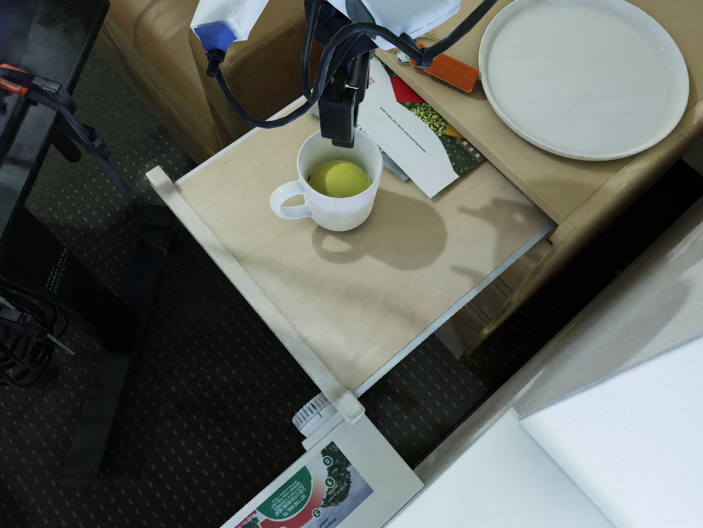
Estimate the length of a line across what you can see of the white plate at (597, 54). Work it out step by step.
Real size ≈ 26.1 cm
Edge pixels: (481, 80), (689, 80)
Size in the image = 689 − 481 = 208 px
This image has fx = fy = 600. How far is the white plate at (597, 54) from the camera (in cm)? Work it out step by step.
Depth = focal length × real size / size in the image = 600 × 26.1 / 208 = 75.3 cm
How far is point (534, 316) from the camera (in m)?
1.407
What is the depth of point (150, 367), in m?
1.344
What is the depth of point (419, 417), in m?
1.314
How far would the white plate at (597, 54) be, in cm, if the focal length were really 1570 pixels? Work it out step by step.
Depth = focal length × real size / size in the image = 1570 × 26.1 / 208 = 197.0 cm
